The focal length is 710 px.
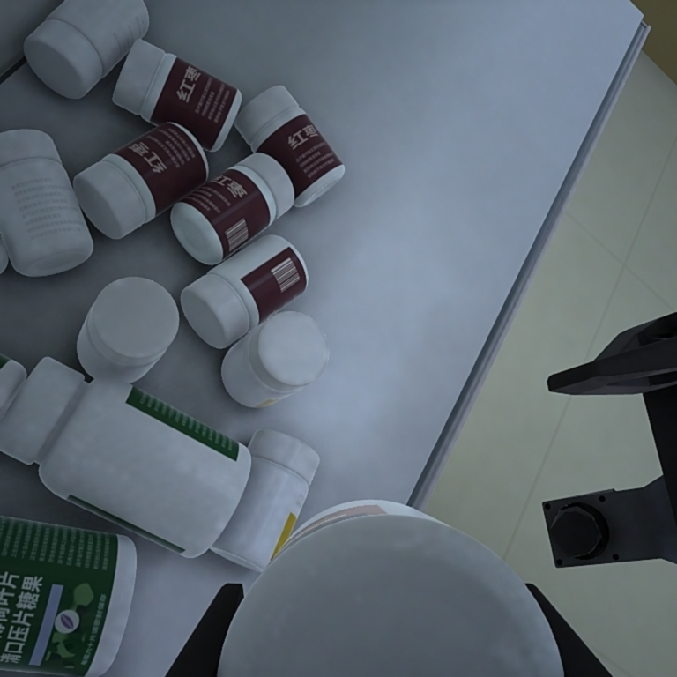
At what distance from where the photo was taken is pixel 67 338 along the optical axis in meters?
0.304

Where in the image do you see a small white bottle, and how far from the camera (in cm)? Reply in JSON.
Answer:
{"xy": [245, 382], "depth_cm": 30.3}

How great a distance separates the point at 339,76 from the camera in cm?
40.7

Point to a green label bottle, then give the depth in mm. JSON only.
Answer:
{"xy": [172, 505], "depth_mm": 260}

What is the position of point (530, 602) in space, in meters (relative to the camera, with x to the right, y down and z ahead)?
(0.026, 0.035, 0.094)

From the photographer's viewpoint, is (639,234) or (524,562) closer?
(524,562)

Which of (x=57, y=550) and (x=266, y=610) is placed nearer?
(x=266, y=610)

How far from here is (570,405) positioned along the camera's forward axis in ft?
4.790

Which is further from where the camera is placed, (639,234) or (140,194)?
(639,234)

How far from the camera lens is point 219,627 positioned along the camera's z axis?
105mm

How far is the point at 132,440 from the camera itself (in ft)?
0.842

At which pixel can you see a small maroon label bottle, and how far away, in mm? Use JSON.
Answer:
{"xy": [162, 178], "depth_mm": 308}

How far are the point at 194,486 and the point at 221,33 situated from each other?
9.79 inches

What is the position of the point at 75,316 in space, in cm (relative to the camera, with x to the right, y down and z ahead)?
(-11.5, -1.0, 30.8)

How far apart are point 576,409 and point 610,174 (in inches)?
24.22

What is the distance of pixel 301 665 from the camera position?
0.303 ft

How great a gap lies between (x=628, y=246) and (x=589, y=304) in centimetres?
22.2

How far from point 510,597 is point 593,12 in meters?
0.544

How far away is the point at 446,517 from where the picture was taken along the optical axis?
1.264 metres

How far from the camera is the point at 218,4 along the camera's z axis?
0.383 m
